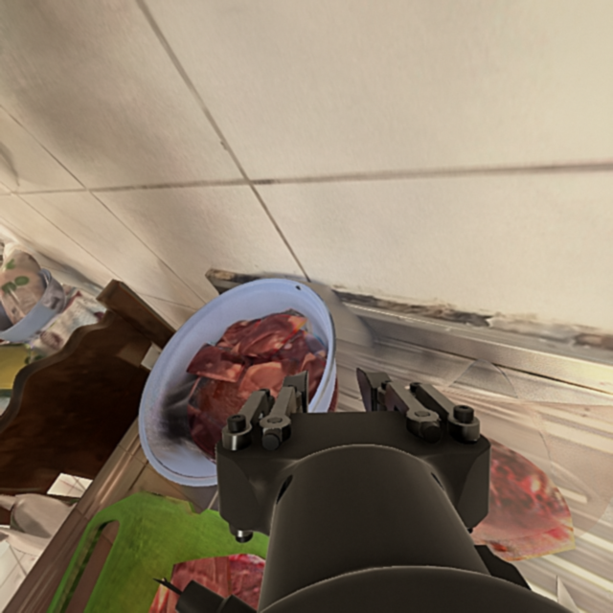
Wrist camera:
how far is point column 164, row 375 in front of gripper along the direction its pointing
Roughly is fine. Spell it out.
Eight inches
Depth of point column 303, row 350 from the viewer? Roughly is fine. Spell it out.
Seventeen inches
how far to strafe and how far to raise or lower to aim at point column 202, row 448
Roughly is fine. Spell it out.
Six inches to the left, five inches down
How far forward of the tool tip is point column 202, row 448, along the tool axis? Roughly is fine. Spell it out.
Six inches
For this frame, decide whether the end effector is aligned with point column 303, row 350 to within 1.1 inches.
No
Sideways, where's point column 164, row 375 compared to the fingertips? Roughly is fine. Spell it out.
Eight inches to the left
